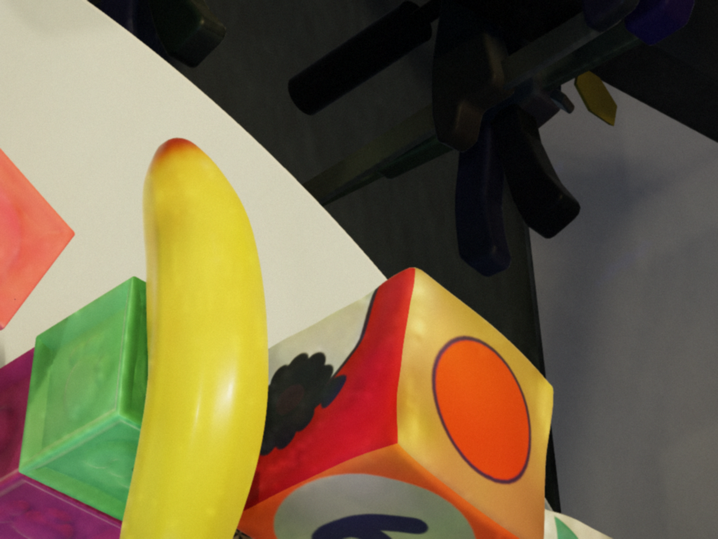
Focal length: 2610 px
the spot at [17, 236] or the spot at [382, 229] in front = spot at [17, 236]
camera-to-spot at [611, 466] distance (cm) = 236.6
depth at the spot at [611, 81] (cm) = 134.1
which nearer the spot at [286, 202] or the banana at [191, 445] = banana at [191, 445]
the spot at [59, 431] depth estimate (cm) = 85.3
